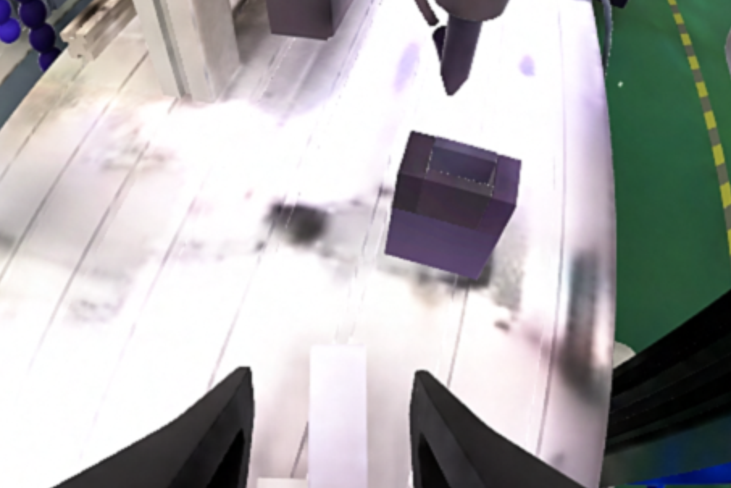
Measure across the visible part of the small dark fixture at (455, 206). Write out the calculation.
True span ≈ 3.6 cm
Endpoints: (395, 190), (508, 221)
Span in pixels = √((508 − 395)² + (221 − 190)²) = 117 px
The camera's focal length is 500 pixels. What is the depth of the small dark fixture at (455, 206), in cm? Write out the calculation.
Distance from the camera = focal length × true span / span in pixels = 500 × 3.6 / 117 = 15.4 cm
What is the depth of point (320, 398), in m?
0.123
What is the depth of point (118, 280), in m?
0.181
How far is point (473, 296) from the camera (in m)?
0.177
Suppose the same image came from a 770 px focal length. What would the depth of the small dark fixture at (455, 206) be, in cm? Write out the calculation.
Distance from the camera = focal length × true span / span in pixels = 770 × 3.6 / 117 = 23.7 cm
